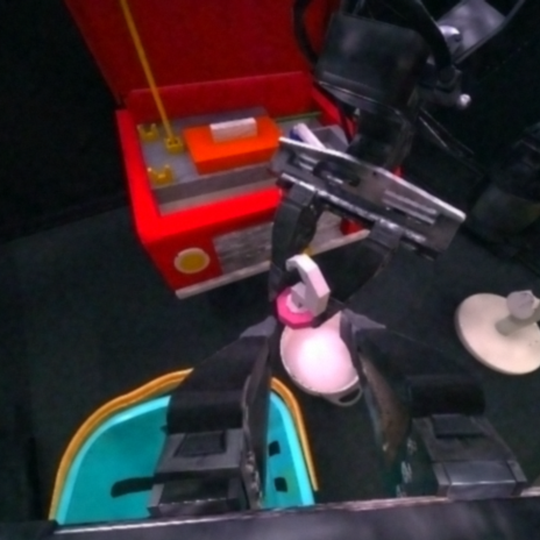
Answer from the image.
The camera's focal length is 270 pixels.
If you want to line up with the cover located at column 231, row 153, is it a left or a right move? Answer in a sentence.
Measured against the claw, the cover located at column 231, row 153 lies left.

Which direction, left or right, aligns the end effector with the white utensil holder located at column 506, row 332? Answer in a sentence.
The side of the gripper that the white utensil holder located at column 506, row 332 is on is the right.

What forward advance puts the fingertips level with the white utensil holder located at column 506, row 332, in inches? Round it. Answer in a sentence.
The approach depth from the fingertips to the white utensil holder located at column 506, row 332 is about 8 in.

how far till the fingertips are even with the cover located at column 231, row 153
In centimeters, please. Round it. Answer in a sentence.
Only counting the approach direction, the cover located at column 231, row 153 is forward of the fingertip plane by 24 cm.

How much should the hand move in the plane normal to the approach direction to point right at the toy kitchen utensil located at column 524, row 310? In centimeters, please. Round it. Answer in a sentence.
The sideways and vertical offset from the gripper's axis to the toy kitchen utensil located at column 524, row 310 is 29 cm right and 11 cm down.

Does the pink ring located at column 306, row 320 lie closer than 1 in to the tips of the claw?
no

